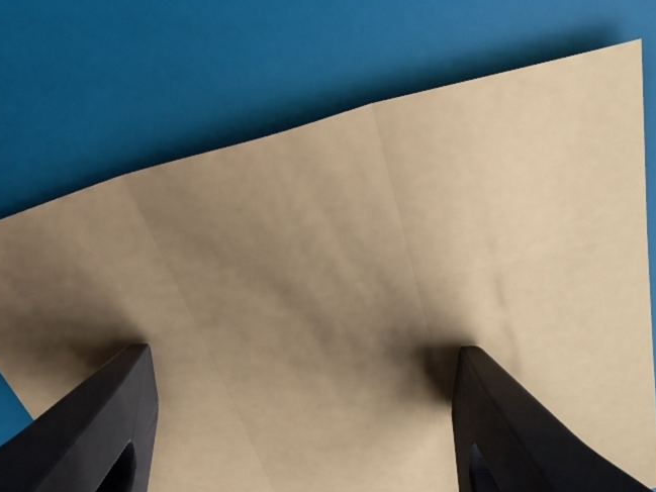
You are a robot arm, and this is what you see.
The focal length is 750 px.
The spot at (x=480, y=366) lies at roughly 10.4 centimetres from the camera.
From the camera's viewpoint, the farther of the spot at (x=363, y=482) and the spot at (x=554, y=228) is the spot at (x=363, y=482).
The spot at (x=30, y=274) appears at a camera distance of 10.6 centimetres.
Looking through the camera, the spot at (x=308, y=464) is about 12.8 centimetres away.
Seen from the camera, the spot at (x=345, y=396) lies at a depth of 11.8 centimetres.
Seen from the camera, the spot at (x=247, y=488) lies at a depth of 13.3 centimetres.
